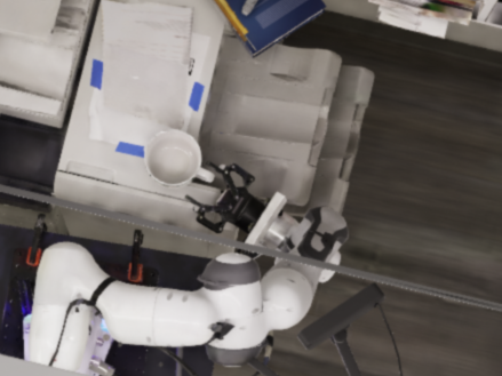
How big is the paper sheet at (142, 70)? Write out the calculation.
True size ~ 25.5 cm
Edge pixels: (138, 117), (148, 2)
Size in the image = sqrt((148 - 138)**2 + (117 - 2)**2) = 115 px
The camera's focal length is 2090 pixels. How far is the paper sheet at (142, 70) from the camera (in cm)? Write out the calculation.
Distance from the camera = focal length * true size / size in the image = 2090 * 25.5 / 115 = 463.4 cm
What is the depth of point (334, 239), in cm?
424.8
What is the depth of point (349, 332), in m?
5.433
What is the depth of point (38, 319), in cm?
394.0
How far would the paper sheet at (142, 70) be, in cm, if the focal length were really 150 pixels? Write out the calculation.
Distance from the camera = focal length * true size / size in the image = 150 * 25.5 / 115 = 33.3 cm
